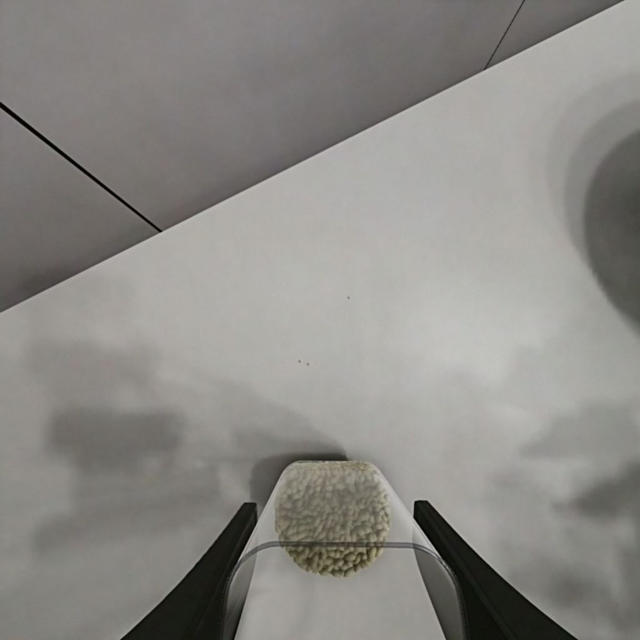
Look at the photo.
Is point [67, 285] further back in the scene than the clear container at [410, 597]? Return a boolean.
True

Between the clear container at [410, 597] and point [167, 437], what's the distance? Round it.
16 cm

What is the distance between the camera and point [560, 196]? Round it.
19 cm

